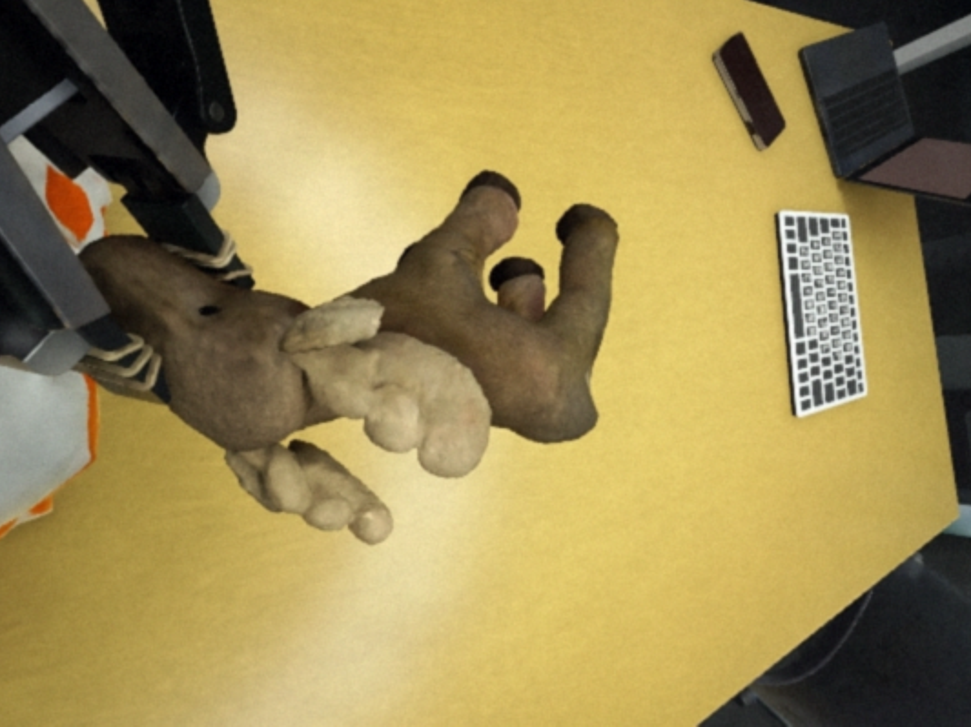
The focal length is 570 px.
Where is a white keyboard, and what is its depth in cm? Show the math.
Pixel: (809, 328)
Edges: (812, 213), (829, 407)
Size in the image = sqrt((829 - 812)^2 + (407 - 213)^2) = 195 px
Actual size: about 29.6 cm
Distance = focal length * actual size / size in the image = 570 * 29.6 / 195 = 86.5 cm
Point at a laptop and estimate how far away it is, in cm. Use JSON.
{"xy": [862, 106], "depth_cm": 96.4}
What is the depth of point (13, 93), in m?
0.113
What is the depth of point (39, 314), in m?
0.122
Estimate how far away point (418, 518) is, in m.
0.510
